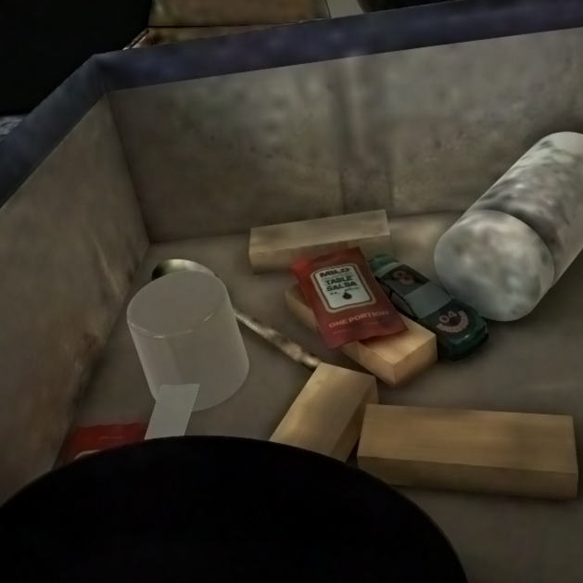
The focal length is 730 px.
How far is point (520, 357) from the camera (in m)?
0.309
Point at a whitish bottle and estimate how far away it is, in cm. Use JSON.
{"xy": [576, 172], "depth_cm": 33.5}
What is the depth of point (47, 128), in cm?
33.9
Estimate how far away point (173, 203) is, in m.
0.423
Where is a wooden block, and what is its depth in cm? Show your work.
Pixel: (393, 443)
Endpoints: (358, 444), (576, 458)
Apparent span = sqrt((576 - 358)**2 + (458 - 444)**2) = 218 px
Real span ~ 7.4 cm
Distance from the camera = focal length * real span / apparent span = 730 * 7.4 / 218 = 24.8 cm
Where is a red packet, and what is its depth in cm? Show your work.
Pixel: (362, 308)
Endpoints: (313, 313), (378, 284)
Apparent span = sqrt((378 - 313)**2 + (313 - 284)**2) = 71 px
Real span ~ 3.4 cm
Distance from the camera = focal length * real span / apparent span = 730 * 3.4 / 71 = 35.0 cm
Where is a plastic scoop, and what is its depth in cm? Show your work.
Pixel: (197, 376)
Endpoints: (177, 271), (198, 410)
Apparent span = sqrt((198 - 177)**2 + (410 - 271)**2) = 141 px
Real span ~ 6.1 cm
Distance from the camera = focal length * real span / apparent span = 730 * 6.1 / 141 = 31.6 cm
